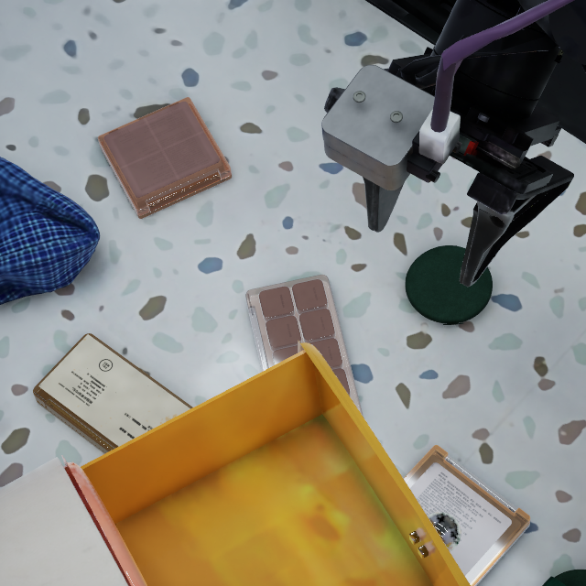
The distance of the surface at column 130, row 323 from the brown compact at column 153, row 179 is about 9.9 centimetres.
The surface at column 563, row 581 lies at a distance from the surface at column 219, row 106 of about 39.4 centimetres.
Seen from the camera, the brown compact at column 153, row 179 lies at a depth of 117.6 centimetres.
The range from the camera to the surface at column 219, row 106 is 121.5 centimetres.
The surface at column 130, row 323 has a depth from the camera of 113.8 centimetres.
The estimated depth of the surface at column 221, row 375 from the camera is 111.6 centimetres.
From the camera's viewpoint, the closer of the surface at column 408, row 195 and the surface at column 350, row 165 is the surface at column 350, row 165.
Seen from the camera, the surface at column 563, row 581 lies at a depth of 103.1 centimetres.
